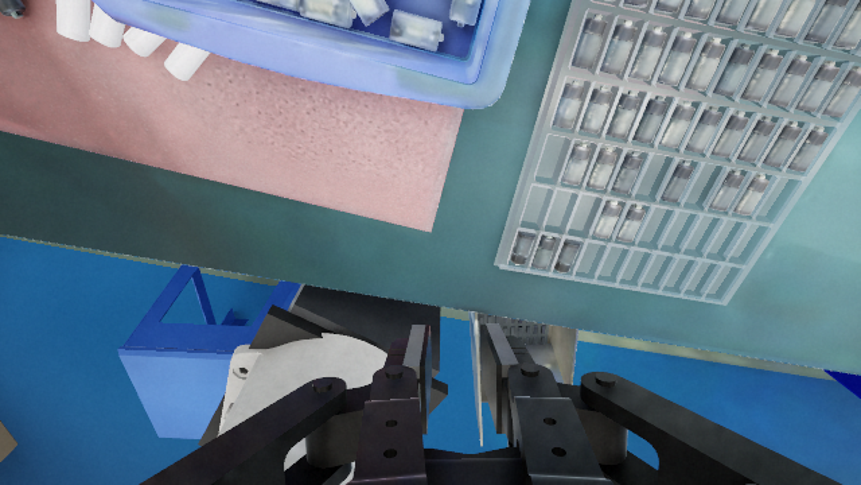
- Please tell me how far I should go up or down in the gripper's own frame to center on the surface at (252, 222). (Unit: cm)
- 3.3 centimetres up
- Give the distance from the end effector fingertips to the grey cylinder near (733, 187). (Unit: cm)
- 22.2 centimetres
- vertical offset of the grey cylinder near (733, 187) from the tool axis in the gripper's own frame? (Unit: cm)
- 5.9 centimetres up
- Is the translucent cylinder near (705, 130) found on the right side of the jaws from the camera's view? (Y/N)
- Y
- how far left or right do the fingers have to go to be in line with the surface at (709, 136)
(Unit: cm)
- 15.3 centimetres right
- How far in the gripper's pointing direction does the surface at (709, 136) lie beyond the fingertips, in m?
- 0.108 metres
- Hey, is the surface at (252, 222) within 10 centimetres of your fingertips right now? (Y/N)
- N
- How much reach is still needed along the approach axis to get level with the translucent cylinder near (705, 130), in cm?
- 10.7 centimetres
